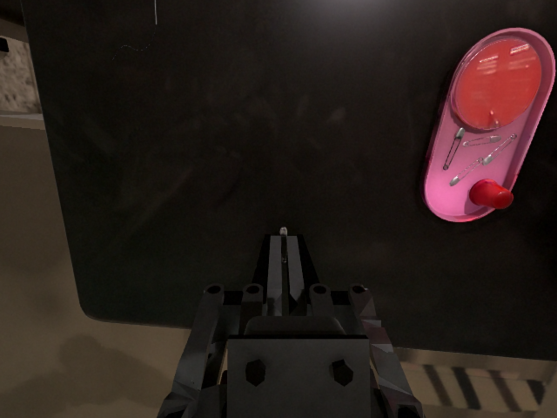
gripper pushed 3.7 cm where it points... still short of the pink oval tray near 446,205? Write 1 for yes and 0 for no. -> 0
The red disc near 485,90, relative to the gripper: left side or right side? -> Right.
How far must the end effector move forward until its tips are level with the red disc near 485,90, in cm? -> Roughly 1.4 cm.
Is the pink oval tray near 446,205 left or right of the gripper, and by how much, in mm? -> 125 mm right.
